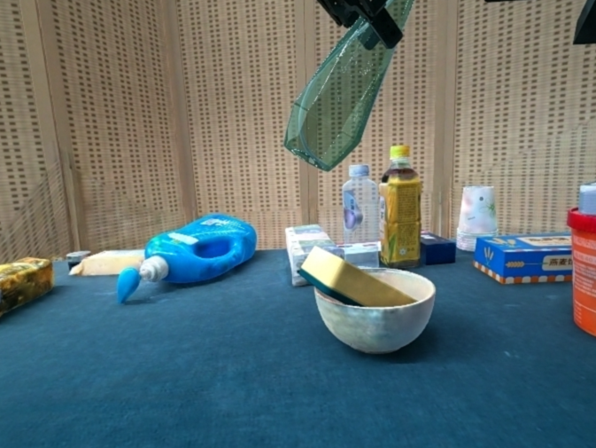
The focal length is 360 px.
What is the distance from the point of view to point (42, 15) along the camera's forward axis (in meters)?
0.961

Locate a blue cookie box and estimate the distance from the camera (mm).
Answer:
(546, 265), 475 mm

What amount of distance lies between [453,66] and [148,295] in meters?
1.157

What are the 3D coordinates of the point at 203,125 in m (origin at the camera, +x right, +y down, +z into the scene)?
(-0.364, -0.379, 1.393)

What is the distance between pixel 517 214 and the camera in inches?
42.71

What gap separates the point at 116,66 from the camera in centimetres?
116.8

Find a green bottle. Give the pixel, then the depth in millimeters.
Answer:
(342,96), 410 millimeters

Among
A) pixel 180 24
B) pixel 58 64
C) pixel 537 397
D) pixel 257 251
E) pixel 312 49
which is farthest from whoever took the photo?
pixel 180 24

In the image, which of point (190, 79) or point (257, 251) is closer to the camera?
point (257, 251)

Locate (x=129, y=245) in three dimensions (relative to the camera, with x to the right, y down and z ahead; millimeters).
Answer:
(-559, 71, 1209)

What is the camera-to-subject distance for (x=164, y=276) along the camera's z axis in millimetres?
540

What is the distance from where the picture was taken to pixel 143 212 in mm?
1259

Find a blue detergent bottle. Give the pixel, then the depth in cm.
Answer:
(205, 255), 61.5 cm

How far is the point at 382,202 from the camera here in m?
0.599

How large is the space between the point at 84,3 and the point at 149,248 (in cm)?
93.4

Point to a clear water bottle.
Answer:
(359,216)

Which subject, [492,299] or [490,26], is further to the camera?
[490,26]

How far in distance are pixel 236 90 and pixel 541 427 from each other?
52.74 inches

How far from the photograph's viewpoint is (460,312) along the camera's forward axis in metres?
0.405

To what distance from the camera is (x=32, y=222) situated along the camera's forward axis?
1006mm

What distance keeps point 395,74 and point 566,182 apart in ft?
2.066
